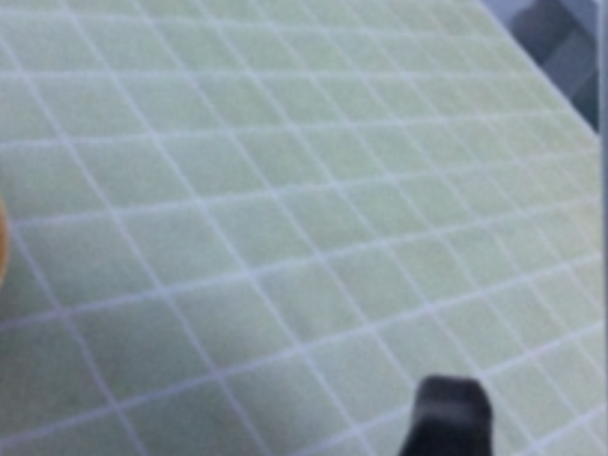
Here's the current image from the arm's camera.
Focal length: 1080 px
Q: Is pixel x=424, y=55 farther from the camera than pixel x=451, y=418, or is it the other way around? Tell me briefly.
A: Pixel x=424, y=55 is the farther one.
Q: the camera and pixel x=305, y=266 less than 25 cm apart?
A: Nope
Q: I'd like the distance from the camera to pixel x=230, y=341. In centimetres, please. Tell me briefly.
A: Approximately 41.8 cm.
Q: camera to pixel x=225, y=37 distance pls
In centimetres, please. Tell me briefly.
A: Roughly 57.6 cm from the viewpoint.
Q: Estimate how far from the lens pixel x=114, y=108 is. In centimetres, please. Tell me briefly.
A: It's 47.6 cm away.
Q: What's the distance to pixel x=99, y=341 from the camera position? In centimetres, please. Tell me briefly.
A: 37.9 cm, roughly.
